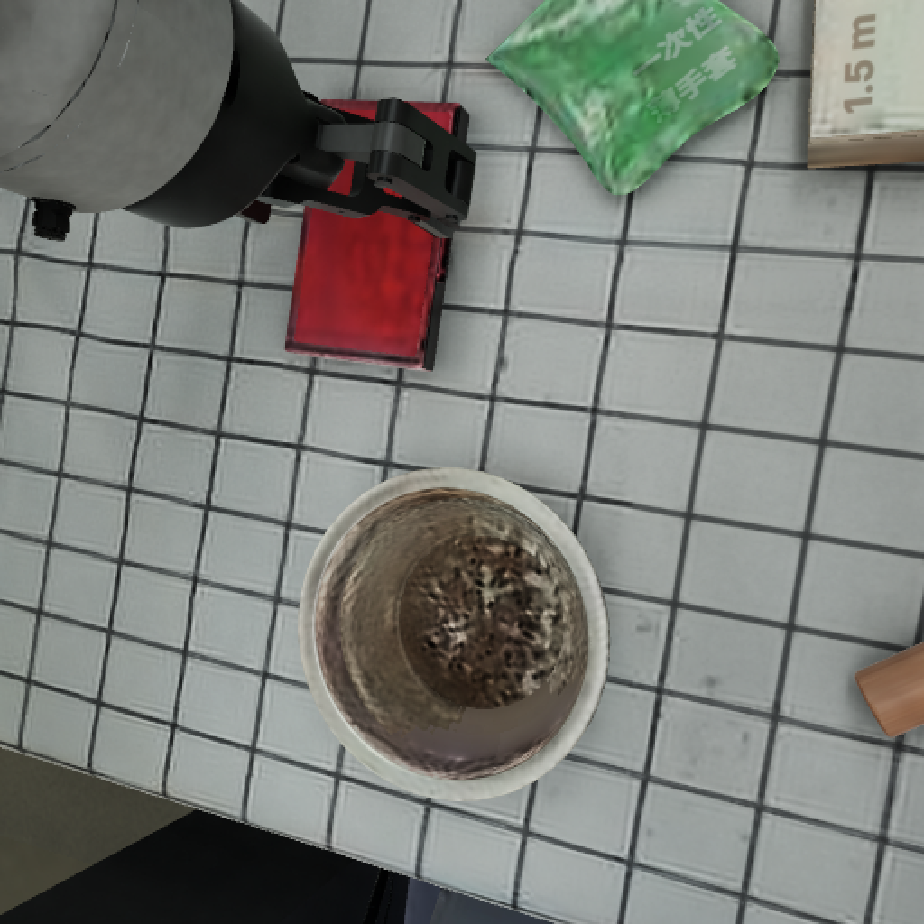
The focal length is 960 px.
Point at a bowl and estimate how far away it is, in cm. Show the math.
Pixel: (511, 744)
Edges: (453, 467), (453, 800)
Size in the image = 800 - 467 = 333 px
True size ≈ 13.4 cm
Distance = focal length · true size / size in the image = 960 · 13.4 / 333 = 38.6 cm
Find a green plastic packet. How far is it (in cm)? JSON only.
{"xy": [713, 62], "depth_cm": 39.8}
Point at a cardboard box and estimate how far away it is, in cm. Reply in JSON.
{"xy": [874, 156], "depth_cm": 37.8}
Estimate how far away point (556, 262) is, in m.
0.432
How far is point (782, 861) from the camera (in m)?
0.395
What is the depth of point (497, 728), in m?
0.419
